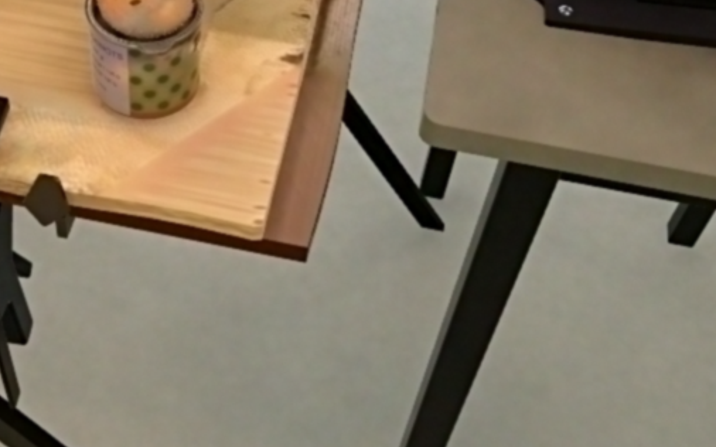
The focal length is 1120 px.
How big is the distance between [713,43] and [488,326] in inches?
10.86

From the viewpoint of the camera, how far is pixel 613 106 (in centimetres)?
71.4

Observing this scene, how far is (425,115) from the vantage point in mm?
692

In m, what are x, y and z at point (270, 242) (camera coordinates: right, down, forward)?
(-0.048, 0.010, 0.612)

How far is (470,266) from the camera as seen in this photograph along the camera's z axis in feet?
2.749

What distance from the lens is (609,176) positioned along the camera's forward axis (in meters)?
0.703

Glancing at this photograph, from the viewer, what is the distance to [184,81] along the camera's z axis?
623 mm

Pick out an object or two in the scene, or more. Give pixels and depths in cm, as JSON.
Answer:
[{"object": "can", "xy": [136, 84], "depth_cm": 60.8}]

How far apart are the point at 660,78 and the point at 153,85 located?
0.330 m

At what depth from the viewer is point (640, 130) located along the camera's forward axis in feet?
2.311

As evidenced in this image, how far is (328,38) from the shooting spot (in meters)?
0.710

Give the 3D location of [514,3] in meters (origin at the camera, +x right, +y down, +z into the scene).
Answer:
(0.105, -0.149, 0.762)

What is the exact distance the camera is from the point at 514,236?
2.622ft

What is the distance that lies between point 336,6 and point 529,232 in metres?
0.209
